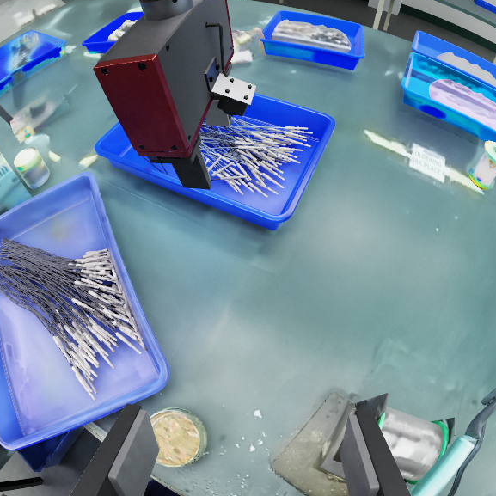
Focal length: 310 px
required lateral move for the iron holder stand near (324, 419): right
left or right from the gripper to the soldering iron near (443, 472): right
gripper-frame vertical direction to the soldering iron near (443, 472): down
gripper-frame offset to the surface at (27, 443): left by 27.5 cm, down by 19.1 cm, forward by 8.9 cm
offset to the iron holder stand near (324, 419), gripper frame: right by 7.4 cm, down by 17.5 cm, forward by 18.0 cm
